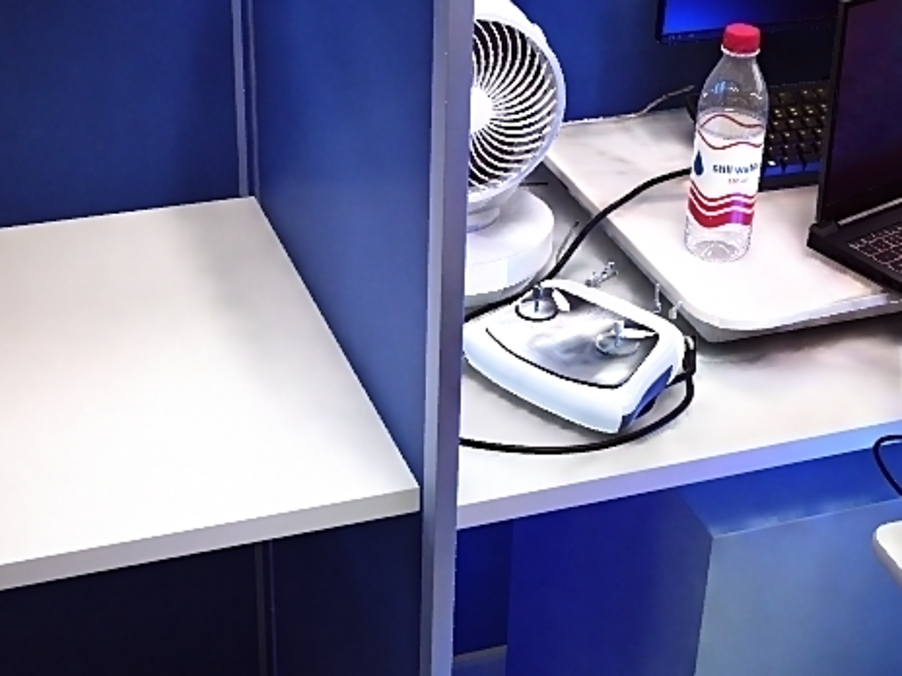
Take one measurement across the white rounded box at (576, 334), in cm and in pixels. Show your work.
True size ≈ 16.0 cm
Endpoints: (514, 303), (670, 381)
Size in pixels = sqrt((670 - 514)^2 + (381 - 303)^2) = 174 px
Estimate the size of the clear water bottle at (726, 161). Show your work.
True size ≈ 20.3 cm
Endpoints: (716, 262), (738, 54)
Size in pixels = sqrt((738 - 716)^2 + (262 - 54)^2) = 209 px
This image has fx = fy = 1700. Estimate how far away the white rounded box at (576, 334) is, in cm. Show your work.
Depth = focal length * true size / size in pixels = 1700 * 16.0 / 174 = 156.3 cm
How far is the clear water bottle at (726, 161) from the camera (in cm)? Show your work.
Depth = focal length * true size / size in pixels = 1700 * 20.3 / 209 = 165.1 cm
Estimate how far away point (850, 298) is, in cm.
158.8
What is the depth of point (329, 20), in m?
1.464
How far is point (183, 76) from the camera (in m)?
1.770
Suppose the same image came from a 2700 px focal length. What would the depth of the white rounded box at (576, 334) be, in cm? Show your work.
Depth = focal length * true size / size in pixels = 2700 * 16.0 / 174 = 248.3 cm
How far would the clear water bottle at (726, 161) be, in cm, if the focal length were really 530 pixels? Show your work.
Depth = focal length * true size / size in pixels = 530 * 20.3 / 209 = 51.5 cm
